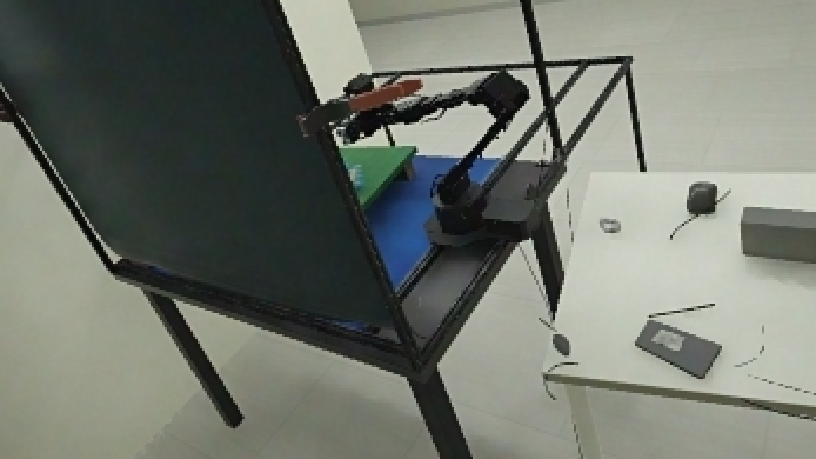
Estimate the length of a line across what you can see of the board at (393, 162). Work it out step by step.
True span ≈ 18.5 cm
Endpoints: (362, 175), (418, 152)
Span in the image = √((418 - 362)² + (175 - 152)²) = 61 px
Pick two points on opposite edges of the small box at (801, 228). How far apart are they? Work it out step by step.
True span ≈ 9.5 cm
Endpoints: (799, 260), (803, 209)
Span in the image = √((803 - 799)² + (260 - 209)²) = 51 px
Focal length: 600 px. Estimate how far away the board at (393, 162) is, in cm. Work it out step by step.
Distance from the camera = focal length × true span / span in the image = 600 × 18.5 / 61 = 182.0 cm
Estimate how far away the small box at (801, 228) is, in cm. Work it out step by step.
Distance from the camera = focal length × true span / span in the image = 600 × 9.5 / 51 = 111.8 cm
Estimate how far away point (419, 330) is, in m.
1.24
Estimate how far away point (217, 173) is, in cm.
122.1
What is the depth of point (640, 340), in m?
1.07
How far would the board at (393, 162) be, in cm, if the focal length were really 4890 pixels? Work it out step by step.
Distance from the camera = focal length × true span / span in the image = 4890 × 18.5 / 61 = 1483.0 cm
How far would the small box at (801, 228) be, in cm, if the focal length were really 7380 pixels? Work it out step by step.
Distance from the camera = focal length × true span / span in the image = 7380 × 9.5 / 51 = 1374.7 cm
